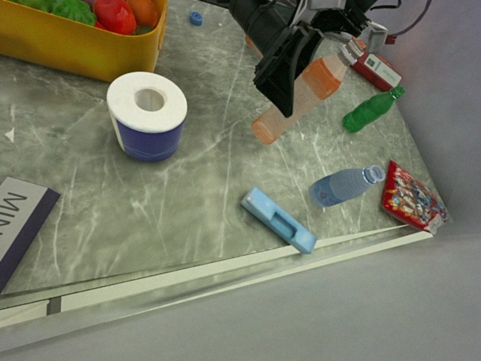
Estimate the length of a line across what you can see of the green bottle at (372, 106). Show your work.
True span ≈ 5.7 cm
Opposite edges: (368, 99), (379, 117)
Apparent span = √((379 − 368)² + (117 − 99)²) = 21 px
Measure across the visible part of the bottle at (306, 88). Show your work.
True span ≈ 5.6 cm
Opposite edges: (296, 78), (320, 102)
Apparent span = √((320 − 296)² + (102 − 78)²) = 34 px
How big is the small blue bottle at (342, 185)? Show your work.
True span ≈ 15.1 cm
Opposite edges: (310, 197), (384, 171)
Apparent span = √((384 − 310)² + (197 − 171)²) = 78 px
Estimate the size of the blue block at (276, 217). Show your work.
True span ≈ 17.2 cm
Opposite edges: (246, 193), (313, 248)
Apparent span = √((313 − 246)² + (248 − 193)²) = 87 px
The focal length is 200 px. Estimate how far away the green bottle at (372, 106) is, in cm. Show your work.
Distance from the camera = focal length × true span ÷ apparent span = 200 × 5.7 ÷ 21 = 54.3 cm
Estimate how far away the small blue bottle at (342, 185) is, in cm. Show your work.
Distance from the camera = focal length × true span ÷ apparent span = 200 × 15.1 ÷ 78 = 38.7 cm
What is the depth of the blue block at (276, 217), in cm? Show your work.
Distance from the camera = focal length × true span ÷ apparent span = 200 × 17.2 ÷ 87 = 39.5 cm
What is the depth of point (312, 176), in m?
0.502
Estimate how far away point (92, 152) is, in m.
0.343
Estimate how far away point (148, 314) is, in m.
0.333
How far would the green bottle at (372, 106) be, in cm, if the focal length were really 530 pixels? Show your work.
Distance from the camera = focal length × true span ÷ apparent span = 530 × 5.7 ÷ 21 = 143.9 cm
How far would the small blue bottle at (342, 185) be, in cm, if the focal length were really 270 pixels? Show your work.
Distance from the camera = focal length × true span ÷ apparent span = 270 × 15.1 ÷ 78 = 52.3 cm
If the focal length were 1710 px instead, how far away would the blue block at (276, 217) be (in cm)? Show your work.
Distance from the camera = focal length × true span ÷ apparent span = 1710 × 17.2 ÷ 87 = 338.1 cm
